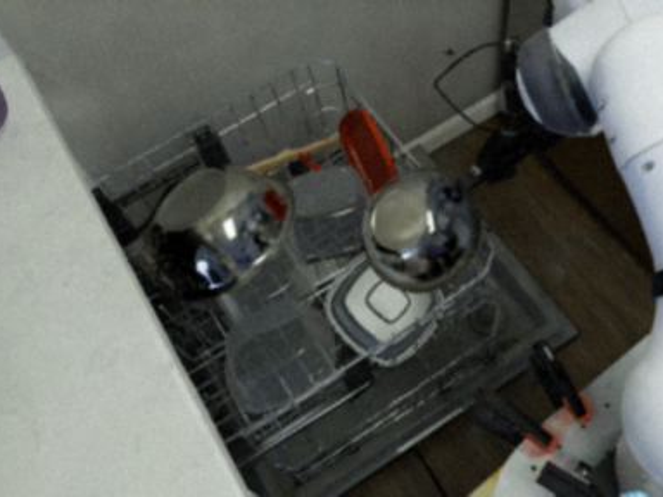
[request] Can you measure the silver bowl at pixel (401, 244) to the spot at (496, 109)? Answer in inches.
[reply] 42.1
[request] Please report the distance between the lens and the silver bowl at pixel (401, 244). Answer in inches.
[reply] 42.3
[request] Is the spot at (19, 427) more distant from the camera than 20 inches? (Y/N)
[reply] Y
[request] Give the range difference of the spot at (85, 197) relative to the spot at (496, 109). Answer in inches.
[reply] -40.9
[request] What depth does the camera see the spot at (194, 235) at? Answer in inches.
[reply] 46.1
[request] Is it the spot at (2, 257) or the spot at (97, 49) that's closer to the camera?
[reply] spot at (2, 257)
